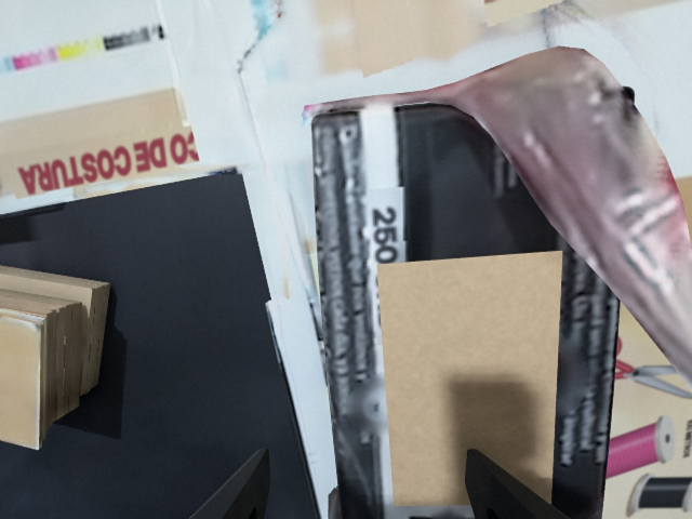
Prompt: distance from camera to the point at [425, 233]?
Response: 103 millimetres

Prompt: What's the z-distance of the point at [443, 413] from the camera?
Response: 112 millimetres

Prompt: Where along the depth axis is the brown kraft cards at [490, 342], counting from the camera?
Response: 105 millimetres

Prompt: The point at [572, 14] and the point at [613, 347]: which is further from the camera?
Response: the point at [572, 14]

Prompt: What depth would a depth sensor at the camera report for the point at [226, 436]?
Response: 188 millimetres

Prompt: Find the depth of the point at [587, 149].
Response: 83 millimetres

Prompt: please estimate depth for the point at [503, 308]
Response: 103 millimetres

